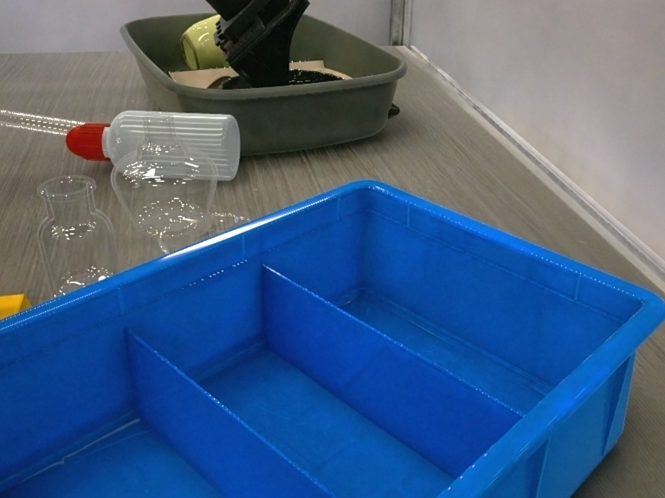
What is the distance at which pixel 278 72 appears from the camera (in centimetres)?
72.0

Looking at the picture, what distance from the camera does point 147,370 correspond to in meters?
0.327

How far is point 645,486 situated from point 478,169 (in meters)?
0.394

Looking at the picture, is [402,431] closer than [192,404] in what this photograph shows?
No

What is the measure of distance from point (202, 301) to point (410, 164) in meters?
0.364

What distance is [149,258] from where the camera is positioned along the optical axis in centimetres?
51.3

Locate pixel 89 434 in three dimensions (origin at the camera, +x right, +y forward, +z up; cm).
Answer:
(-11.8, 34.3, -9.0)

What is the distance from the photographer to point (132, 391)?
350mm

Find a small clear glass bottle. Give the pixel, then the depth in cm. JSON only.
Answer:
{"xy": [68, 234], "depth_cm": 43.0}

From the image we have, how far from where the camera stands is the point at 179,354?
36.5cm

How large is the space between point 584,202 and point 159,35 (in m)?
0.582

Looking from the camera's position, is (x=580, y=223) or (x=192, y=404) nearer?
(x=192, y=404)

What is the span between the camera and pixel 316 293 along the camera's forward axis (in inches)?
16.84

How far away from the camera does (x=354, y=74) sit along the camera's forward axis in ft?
2.713

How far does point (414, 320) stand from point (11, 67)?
0.771m

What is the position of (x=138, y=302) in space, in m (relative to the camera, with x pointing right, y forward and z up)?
(-0.091, 0.332, -0.025)

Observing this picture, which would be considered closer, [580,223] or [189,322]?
[189,322]

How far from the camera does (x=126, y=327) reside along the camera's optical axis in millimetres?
332
